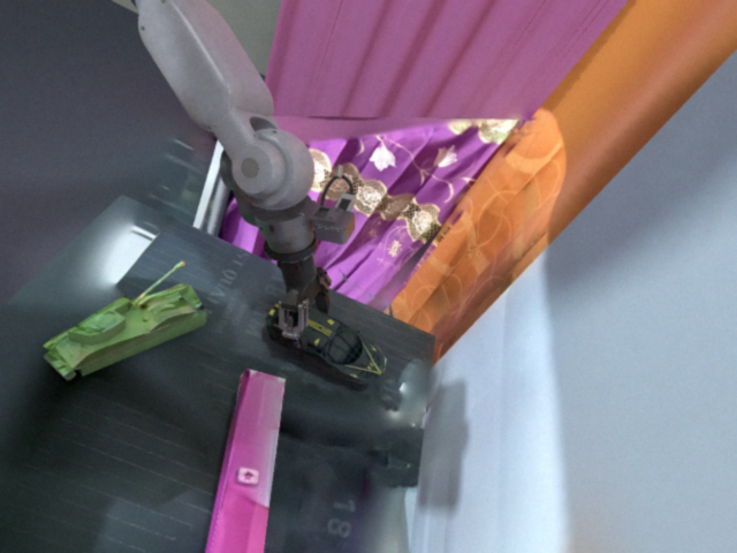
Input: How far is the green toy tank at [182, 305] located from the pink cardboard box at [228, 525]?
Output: They're about 0.327 m apart.
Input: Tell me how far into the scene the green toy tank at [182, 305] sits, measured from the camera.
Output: It's 0.680 m away.
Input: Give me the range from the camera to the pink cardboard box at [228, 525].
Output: It's about 0.471 m away.
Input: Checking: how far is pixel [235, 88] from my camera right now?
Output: Depth: 0.500 m.
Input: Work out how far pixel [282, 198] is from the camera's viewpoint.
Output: That's 0.521 m.
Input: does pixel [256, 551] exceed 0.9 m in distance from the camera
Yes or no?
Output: No.
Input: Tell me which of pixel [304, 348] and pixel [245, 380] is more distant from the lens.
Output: Farther: pixel [304, 348]
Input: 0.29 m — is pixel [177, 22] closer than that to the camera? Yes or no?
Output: No.
